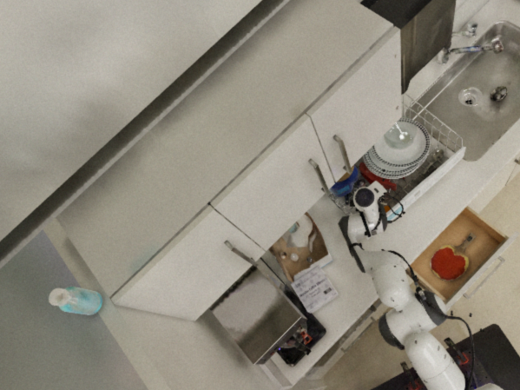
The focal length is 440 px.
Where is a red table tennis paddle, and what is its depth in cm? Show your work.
Position in the image: (449, 265)
Edges: (449, 245), (463, 273)
Apparent size = sqrt((463 - 449)**2 + (273 - 245)**2) = 31 px
Actual size ~ 14.1 cm
Depth = focal length * actual size / apparent size = 440 * 14.1 / 31 = 200.1 cm
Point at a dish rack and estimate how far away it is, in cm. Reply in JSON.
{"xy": [433, 179], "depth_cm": 184.8}
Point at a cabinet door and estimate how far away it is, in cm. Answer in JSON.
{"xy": [346, 130], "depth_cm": 133.5}
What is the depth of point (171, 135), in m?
1.210
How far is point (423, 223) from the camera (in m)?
1.901
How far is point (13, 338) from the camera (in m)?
1.103
